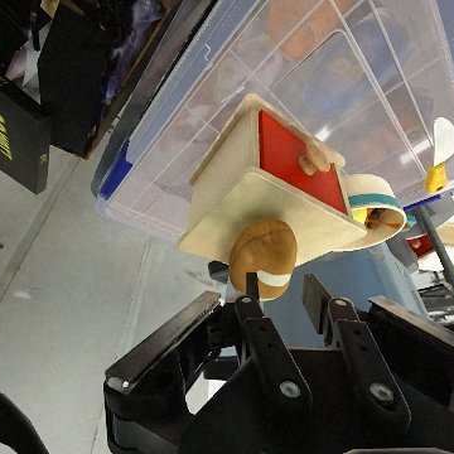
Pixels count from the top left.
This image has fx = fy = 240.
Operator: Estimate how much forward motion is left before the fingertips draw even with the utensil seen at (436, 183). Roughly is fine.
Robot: 17 cm
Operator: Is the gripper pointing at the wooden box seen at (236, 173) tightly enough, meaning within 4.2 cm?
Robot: no
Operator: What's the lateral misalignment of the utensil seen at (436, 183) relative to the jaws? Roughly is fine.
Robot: 23 cm right
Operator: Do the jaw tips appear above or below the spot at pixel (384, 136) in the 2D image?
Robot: below
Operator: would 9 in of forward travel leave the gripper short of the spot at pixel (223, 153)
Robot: no
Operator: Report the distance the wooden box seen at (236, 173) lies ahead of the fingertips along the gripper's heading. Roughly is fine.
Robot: 5 cm
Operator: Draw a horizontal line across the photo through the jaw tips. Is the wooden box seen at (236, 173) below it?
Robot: no
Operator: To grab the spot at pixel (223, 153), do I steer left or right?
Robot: left
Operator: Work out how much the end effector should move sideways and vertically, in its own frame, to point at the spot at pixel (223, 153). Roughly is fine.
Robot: 5 cm left, 10 cm up
